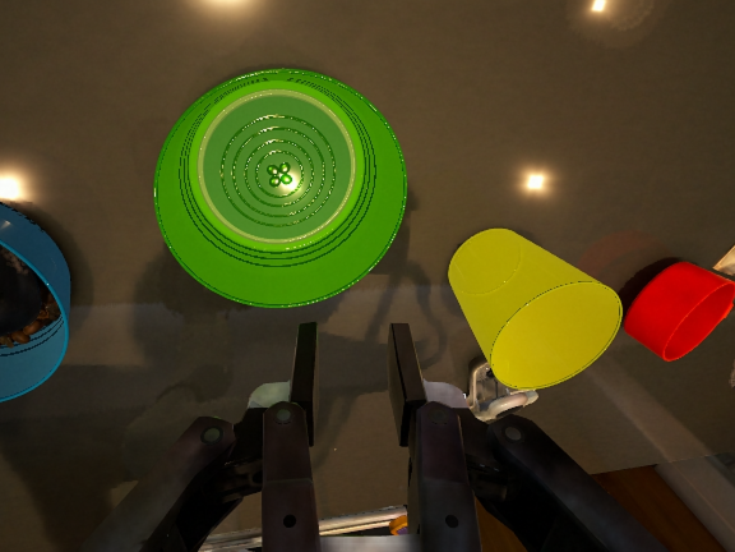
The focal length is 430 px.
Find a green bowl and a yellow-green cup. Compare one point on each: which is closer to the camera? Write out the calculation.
Green bowl: pixel (250, 159), depth: about 23.2 cm
Yellow-green cup: pixel (573, 320), depth: about 26.9 cm
Comparison: 23.2 < 26.9
Closer to the camera: green bowl
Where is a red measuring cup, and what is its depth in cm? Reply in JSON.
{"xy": [671, 311], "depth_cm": 30.9}
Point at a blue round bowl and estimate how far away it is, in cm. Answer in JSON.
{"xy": [8, 366], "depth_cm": 24.9}
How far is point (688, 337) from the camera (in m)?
0.352
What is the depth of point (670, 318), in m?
0.309
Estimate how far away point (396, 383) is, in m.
0.135
